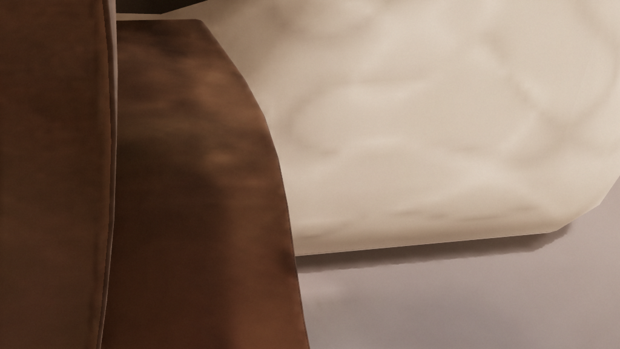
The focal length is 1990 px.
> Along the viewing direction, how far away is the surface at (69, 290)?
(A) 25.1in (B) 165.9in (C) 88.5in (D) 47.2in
(A) 25.1in
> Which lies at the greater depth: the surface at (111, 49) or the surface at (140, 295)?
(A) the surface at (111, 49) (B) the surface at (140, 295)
(B) the surface at (140, 295)
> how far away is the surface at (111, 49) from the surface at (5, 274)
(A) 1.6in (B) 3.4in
(B) 3.4in
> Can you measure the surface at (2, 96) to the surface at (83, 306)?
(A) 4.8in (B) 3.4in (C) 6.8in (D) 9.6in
(B) 3.4in
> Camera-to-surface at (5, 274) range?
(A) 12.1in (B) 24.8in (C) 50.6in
(B) 24.8in
